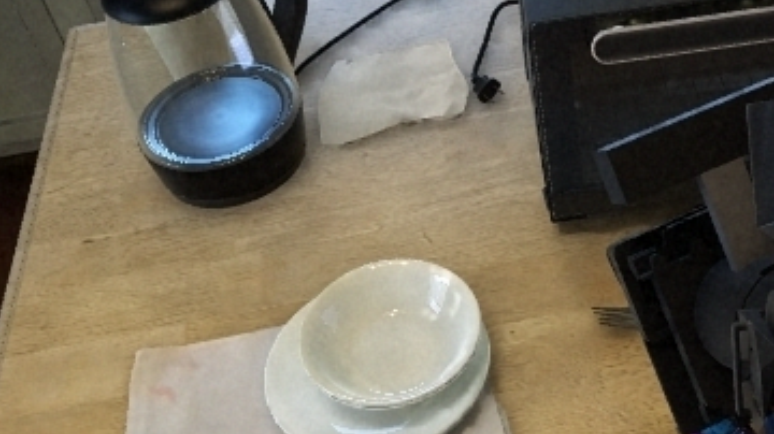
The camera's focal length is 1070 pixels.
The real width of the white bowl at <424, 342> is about 0.14 m.
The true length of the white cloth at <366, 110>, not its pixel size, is 0.15 m.
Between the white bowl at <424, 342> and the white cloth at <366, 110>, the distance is 0.30 m.
